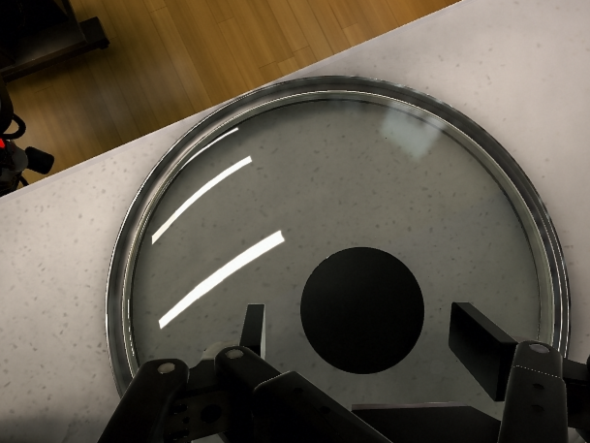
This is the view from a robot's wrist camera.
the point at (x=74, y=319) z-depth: 231 mm
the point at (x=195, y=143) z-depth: 235 mm
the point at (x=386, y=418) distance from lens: 90 mm
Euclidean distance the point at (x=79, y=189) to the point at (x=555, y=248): 299 mm
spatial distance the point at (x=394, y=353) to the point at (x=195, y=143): 164 mm
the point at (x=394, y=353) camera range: 173 mm
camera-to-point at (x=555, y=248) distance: 236 mm
